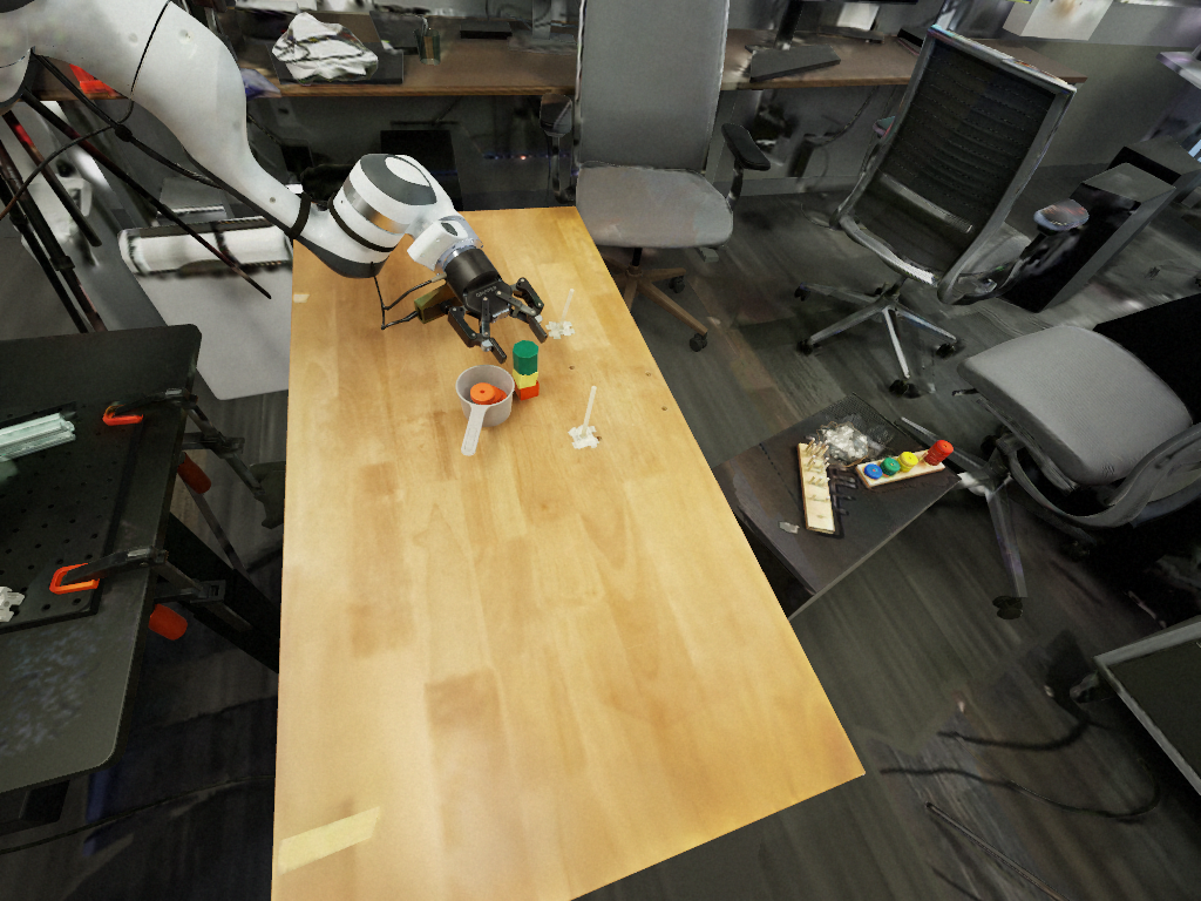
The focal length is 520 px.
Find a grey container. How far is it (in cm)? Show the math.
Location: (475, 411)
Edges: (463, 411), (511, 406)
Span in pixels = sqrt((511 - 463)^2 + (411 - 406)^2) = 48 px
Actual span: about 7.2 cm
Distance from the camera = focal length * actual span / span in pixels = 520 * 7.2 / 48 = 78.0 cm
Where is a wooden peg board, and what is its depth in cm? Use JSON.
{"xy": [818, 473], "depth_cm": 113.1}
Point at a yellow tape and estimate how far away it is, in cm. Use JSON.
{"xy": [358, 827], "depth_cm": 50.4}
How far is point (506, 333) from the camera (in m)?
0.946
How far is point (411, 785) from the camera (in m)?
0.529
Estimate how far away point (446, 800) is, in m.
0.525
